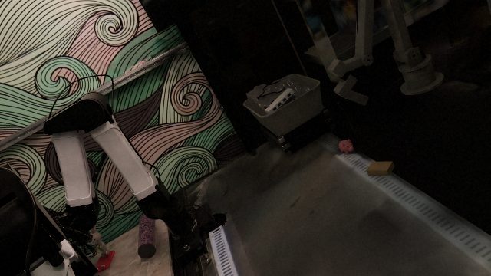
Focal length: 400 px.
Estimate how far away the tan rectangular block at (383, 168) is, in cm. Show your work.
True span ≈ 5.3 cm
Edges: (367, 169), (393, 168)
Span in the image = √((393 − 367)² + (169 − 168)²) = 26 px
Depth = focal length × true span / span in the image = 400 × 5.3 / 26 = 81.5 cm
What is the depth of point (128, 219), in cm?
129.6
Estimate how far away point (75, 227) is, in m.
0.888
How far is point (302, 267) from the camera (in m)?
0.727
